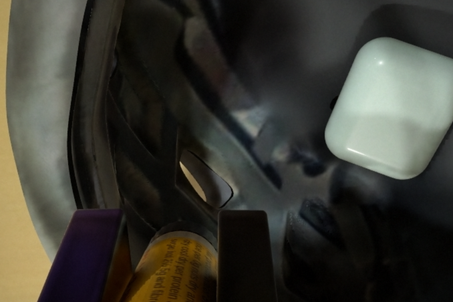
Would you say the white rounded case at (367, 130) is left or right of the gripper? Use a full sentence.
To line up with the white rounded case at (367, 130), the gripper must shift right.

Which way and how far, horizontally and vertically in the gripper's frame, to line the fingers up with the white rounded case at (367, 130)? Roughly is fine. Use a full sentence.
Aligning the claw with the white rounded case at (367, 130) in the end effector's frame takes 6 cm right and 4 cm down.

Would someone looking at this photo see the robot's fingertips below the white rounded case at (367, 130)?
Yes.

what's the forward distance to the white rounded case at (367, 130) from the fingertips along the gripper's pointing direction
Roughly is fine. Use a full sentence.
The forward distance from the fingertips along the gripper's pointing direction to the white rounded case at (367, 130) is 13 cm.

